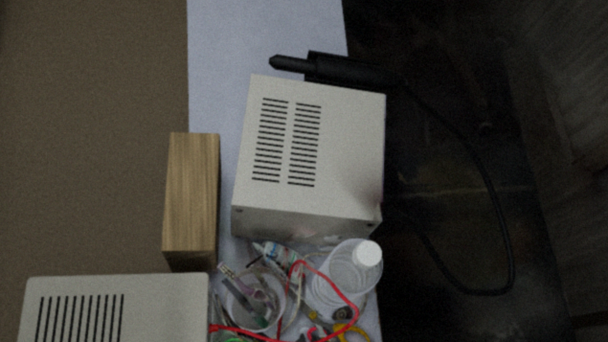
Under 30 cm from the camera, the soldering station seen at (328, 155)? Return a boolean.
Answer:
false
Under 40 cm from the camera, the toothbrush seen at (250, 291)? Return a boolean.
Answer:
false
Under 77 cm from the camera, the point at (395, 34)? Return a boolean.
Answer:
false
Under 200 cm from the camera, the red cable seen at (329, 282)? Return a boolean.
Answer:
true
Under 35 cm from the camera, the power supply seen at (126, 315)? Return a boolean.
Answer:
false
Under 100 cm from the camera, the wooden block seen at (180, 227)? Return a boolean.
Answer:
true
What's the camera depth reading for the point at (168, 232), in cm? Digits only.
Answer:
62.4
The point at (407, 32) and the point at (16, 215): which one is nearer to the camera?
Answer:
point at (16, 215)
